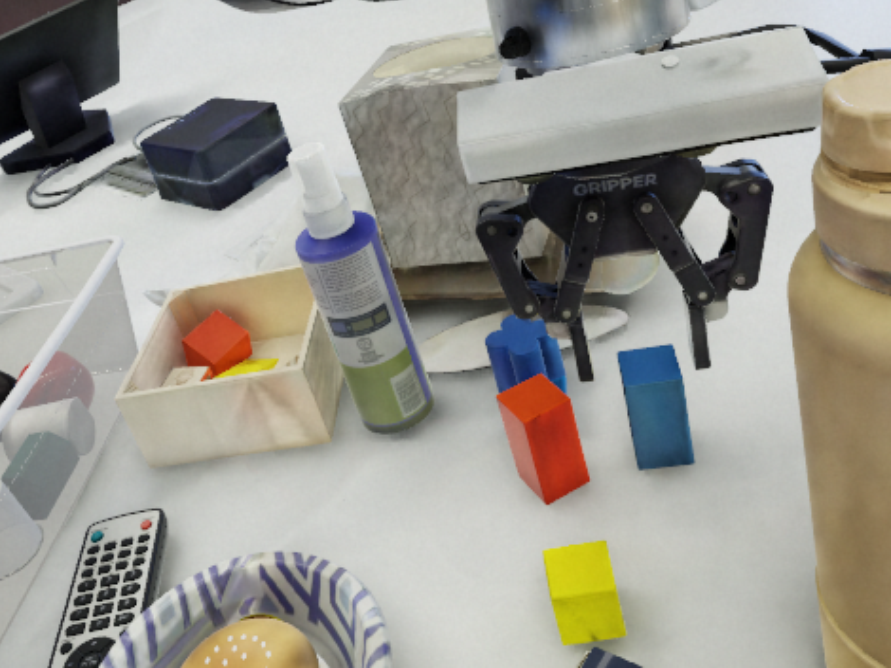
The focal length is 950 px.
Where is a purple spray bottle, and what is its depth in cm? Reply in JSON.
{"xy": [370, 329], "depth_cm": 56.6}
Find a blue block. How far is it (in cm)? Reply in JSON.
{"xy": [654, 437], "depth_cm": 50.4}
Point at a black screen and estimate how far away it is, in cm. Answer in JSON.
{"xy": [12, 74], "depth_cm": 123.8}
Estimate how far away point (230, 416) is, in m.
0.614
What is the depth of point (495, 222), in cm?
46.8
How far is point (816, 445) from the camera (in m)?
0.322
